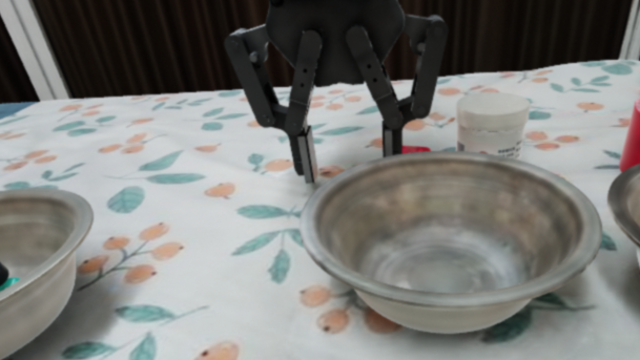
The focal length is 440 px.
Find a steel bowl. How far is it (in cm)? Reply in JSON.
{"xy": [491, 262], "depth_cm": 24.2}
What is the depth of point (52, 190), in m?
0.253
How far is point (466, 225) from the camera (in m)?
0.260
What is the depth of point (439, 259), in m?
0.246
